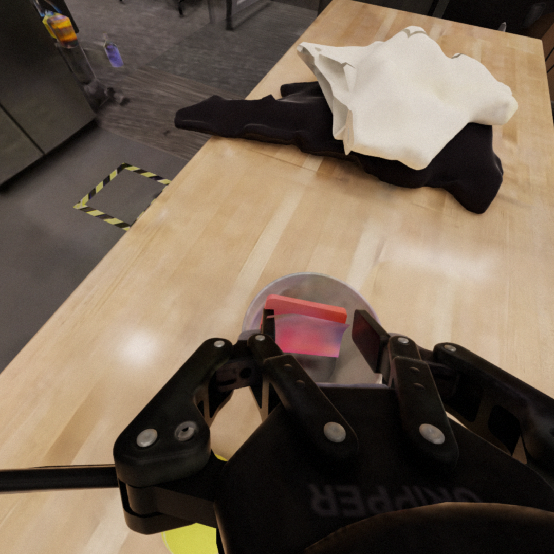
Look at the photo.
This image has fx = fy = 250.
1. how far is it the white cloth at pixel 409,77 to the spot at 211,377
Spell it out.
four hundred forty-six millimetres
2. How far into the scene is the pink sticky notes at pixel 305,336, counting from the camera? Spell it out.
one hundred seventy-eight millimetres
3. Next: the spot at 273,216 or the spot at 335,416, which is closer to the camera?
the spot at 335,416
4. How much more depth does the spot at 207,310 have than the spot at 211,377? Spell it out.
one hundred ninety-one millimetres
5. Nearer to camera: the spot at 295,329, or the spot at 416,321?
the spot at 295,329
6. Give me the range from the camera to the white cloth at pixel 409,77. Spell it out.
three hundred thirty-eight millimetres
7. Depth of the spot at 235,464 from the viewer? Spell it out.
sixty-two millimetres
